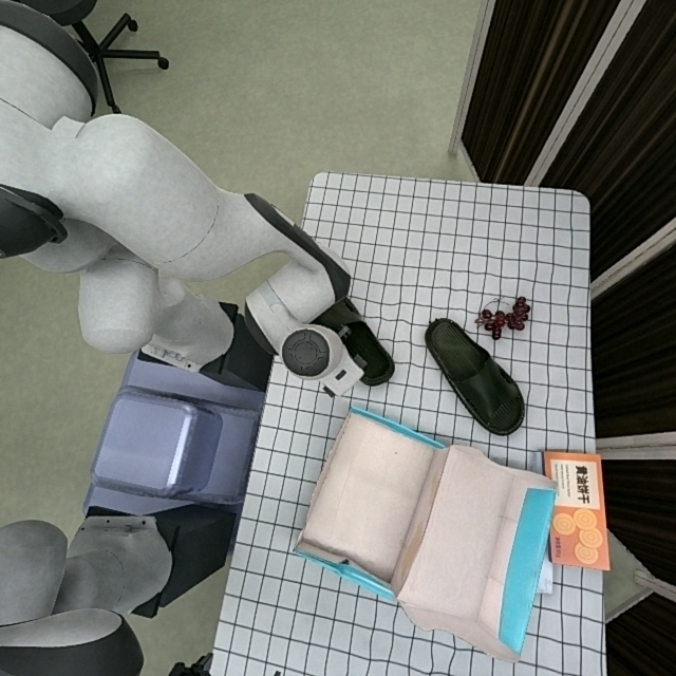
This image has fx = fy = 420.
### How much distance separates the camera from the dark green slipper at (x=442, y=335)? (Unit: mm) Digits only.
930

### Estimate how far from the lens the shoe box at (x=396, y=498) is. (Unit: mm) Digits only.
862

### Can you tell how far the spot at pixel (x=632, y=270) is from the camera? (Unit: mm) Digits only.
1052

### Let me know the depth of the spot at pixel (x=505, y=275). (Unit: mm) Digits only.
976

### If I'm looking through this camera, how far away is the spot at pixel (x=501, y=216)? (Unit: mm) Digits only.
1020

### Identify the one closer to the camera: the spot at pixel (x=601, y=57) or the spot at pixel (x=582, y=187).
spot at pixel (x=601, y=57)

